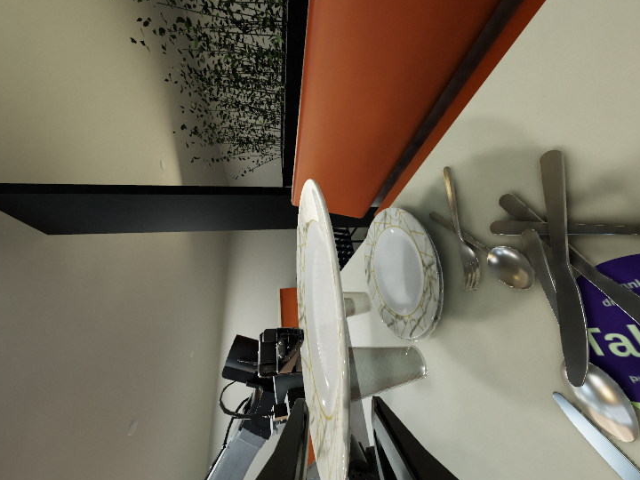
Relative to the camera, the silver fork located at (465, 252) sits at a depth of 293 millimeters.
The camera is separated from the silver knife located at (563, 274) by 191 millimeters.
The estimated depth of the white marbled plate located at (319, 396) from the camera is 209 millimeters.
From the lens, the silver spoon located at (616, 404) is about 165 millimeters away.
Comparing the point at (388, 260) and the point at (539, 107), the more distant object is the point at (388, 260).
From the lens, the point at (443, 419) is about 352 millimeters away.
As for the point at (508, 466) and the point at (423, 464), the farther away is the point at (508, 466).
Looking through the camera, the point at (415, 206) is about 394 millimeters away.
